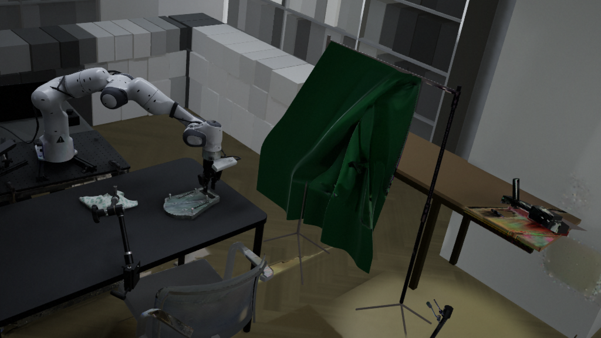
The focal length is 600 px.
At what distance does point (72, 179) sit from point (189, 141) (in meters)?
0.63

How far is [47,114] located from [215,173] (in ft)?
2.67

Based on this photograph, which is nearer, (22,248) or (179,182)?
(22,248)

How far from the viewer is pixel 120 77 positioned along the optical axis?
2.71 meters

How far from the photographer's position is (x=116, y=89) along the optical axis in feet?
8.62

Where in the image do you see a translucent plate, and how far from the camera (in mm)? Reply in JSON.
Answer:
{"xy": [182, 204], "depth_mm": 2783}

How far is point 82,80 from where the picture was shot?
2.66 m

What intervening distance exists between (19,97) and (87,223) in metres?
1.10

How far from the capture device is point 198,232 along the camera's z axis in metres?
2.64

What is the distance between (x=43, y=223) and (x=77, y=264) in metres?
0.33

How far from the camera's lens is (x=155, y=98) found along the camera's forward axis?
266.3cm

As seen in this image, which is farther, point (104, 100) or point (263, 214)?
point (263, 214)

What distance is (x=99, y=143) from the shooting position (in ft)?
10.52

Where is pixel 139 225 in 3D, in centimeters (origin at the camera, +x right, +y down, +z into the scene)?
(-70.9, 25.0, 263.1)

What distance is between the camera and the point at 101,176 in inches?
115.92

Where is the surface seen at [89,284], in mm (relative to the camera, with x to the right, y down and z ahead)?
(-802, 438, 2262)

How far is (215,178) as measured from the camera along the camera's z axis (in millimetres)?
2879

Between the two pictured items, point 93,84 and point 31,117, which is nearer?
point 93,84
